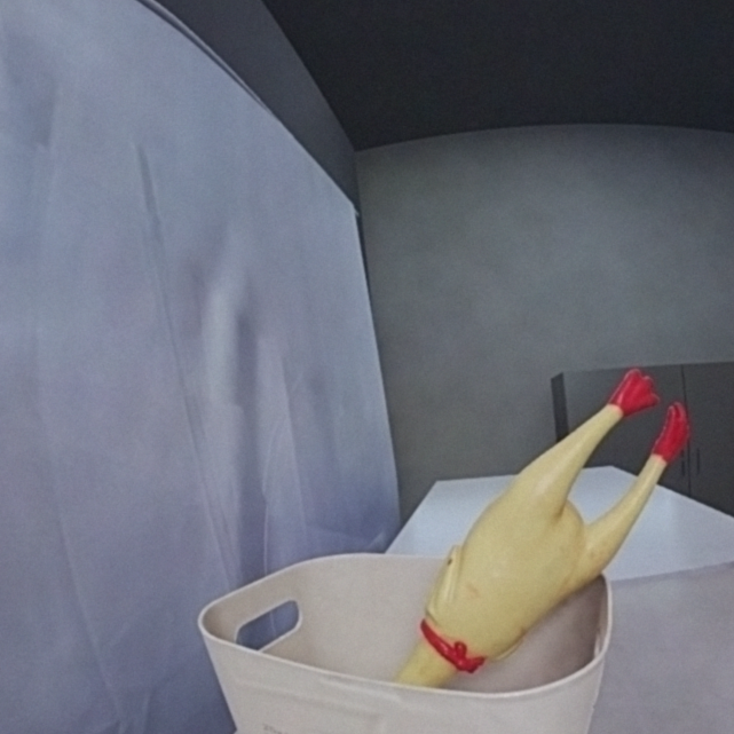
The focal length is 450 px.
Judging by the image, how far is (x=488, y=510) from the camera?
0.25 meters

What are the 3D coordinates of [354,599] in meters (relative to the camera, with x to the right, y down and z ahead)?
(-0.011, 0.198, 0.350)

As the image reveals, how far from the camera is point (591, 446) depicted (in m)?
0.24

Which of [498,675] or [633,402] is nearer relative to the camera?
[633,402]

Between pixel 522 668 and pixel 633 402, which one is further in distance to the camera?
pixel 522 668

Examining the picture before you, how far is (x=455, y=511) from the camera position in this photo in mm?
1120

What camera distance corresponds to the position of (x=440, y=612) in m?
0.23

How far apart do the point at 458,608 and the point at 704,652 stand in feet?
1.06

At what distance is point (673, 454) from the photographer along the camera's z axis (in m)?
0.24

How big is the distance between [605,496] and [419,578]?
3.110 ft

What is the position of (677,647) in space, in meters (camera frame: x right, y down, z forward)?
(0.322, 0.267, 0.316)

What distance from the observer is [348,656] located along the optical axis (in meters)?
0.34

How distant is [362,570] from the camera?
354 mm

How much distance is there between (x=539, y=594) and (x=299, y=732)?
0.16 m

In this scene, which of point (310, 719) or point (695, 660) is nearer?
point (310, 719)

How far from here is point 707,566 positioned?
471 millimetres

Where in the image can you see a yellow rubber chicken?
[499,559]

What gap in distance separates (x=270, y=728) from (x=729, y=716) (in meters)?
0.35
